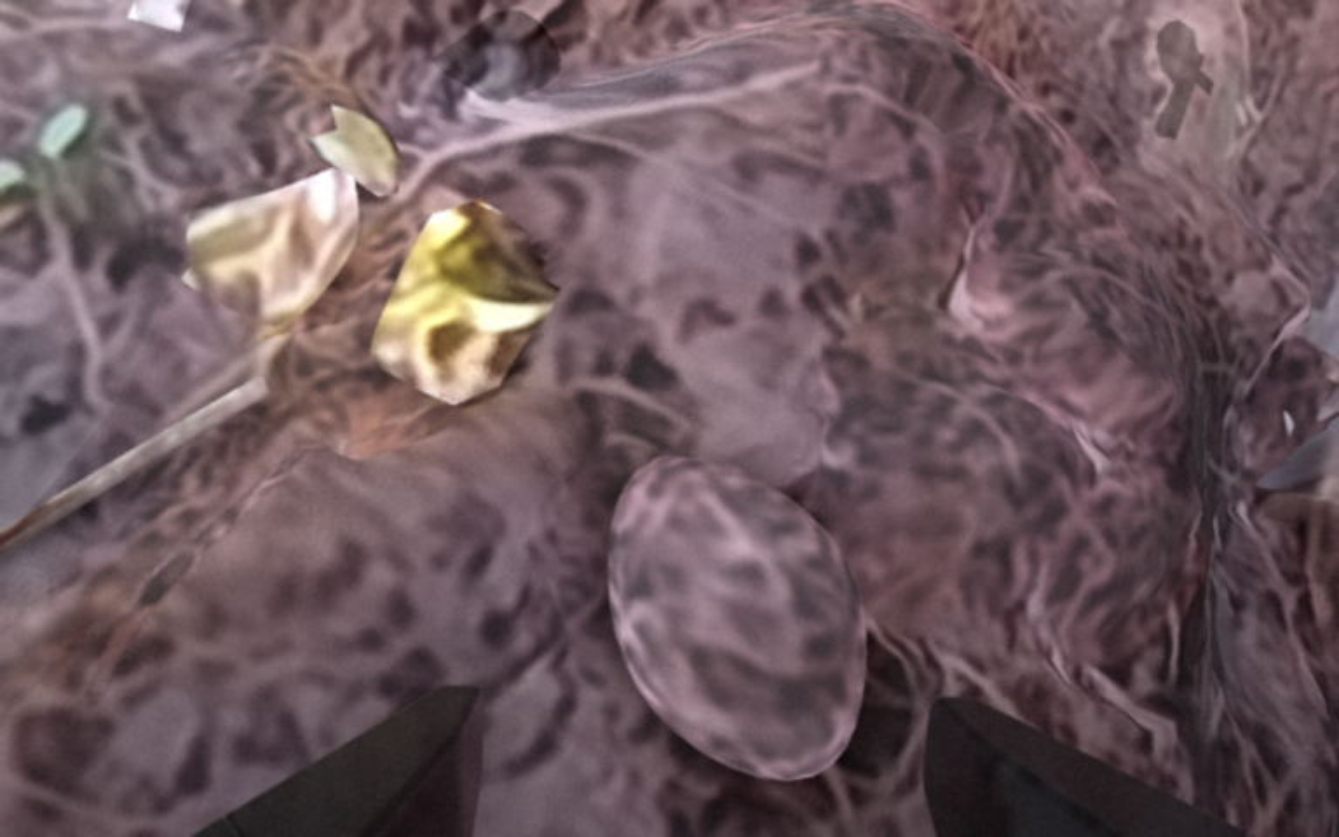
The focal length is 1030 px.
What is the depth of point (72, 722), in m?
0.143
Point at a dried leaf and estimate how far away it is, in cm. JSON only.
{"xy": [349, 140], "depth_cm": 20.8}
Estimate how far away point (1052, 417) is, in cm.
15.9
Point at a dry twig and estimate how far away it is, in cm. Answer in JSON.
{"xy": [40, 522], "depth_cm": 17.4}
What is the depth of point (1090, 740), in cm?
14.8
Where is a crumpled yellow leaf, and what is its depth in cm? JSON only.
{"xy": [441, 332], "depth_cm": 17.5}
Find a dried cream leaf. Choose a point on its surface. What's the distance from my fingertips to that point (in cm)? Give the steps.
Where the fingertips would meet: at (705, 742), depth: about 10.6 cm
Dried cream leaf: at (271, 236), depth: about 20.1 cm
Ahead = object depth - fingertip depth = 20.1 - 10.6 = 9.5 cm
Right of the fingertips: about -8.1 cm
Down from the fingertips: about -6.9 cm
Distance = sqrt(ahead^2 + right^2 + down^2) = sqrt(9.5^2 + (-8.1)^2 + (-6.9)^2) = 14.3 cm
